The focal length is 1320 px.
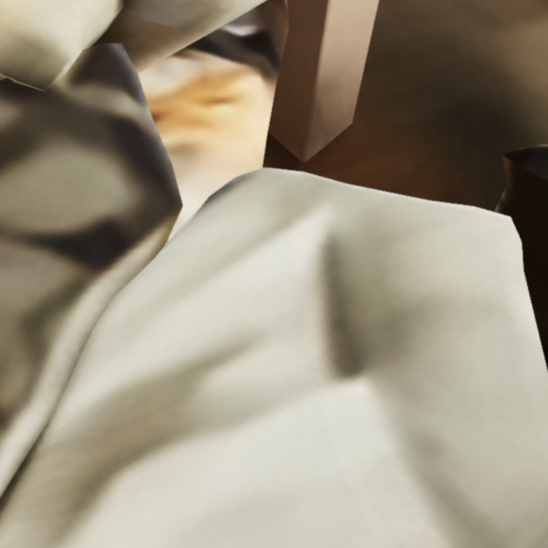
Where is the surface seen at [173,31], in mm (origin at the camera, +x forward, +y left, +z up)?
(430, 33, 80)

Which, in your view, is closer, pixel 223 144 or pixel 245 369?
pixel 245 369

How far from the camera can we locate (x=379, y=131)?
3.213 ft

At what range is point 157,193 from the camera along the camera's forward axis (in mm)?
406

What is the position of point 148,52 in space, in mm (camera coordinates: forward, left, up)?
(442, 42, 74)

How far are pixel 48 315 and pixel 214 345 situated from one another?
47 mm

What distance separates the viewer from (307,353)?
1.216 ft

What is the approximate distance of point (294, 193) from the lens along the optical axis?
1.288ft

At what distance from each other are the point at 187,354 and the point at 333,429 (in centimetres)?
4.6

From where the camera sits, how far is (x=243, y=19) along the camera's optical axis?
1.927 ft

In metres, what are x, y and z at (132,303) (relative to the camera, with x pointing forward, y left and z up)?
(0.380, 0.041, -0.008)

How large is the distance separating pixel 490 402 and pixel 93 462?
11.0cm

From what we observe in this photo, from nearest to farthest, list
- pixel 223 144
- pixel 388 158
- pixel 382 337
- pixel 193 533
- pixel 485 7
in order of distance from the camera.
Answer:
pixel 193 533
pixel 382 337
pixel 223 144
pixel 388 158
pixel 485 7

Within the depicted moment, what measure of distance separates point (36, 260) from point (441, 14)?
0.713 metres

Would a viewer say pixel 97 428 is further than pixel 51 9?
No

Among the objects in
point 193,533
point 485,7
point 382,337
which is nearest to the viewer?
point 193,533

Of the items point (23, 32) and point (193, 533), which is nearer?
point (193, 533)

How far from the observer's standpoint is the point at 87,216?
0.387 meters

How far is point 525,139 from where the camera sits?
0.985m

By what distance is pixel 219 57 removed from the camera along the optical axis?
1.829 feet

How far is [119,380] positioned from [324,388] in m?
0.057

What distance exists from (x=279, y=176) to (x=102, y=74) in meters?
0.066

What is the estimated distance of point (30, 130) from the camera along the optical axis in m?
0.388
